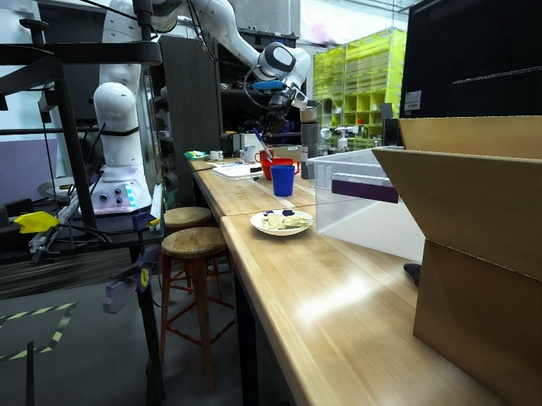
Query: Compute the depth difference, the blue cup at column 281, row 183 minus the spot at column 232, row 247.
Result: 32 centimetres.
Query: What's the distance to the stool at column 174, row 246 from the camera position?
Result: 128 centimetres.
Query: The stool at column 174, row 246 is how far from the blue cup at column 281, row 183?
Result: 66 centimetres.
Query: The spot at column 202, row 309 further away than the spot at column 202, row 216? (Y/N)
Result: N.
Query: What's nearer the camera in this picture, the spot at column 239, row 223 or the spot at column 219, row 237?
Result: The spot at column 239, row 223.
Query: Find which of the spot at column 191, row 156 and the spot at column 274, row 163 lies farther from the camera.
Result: The spot at column 191, row 156.
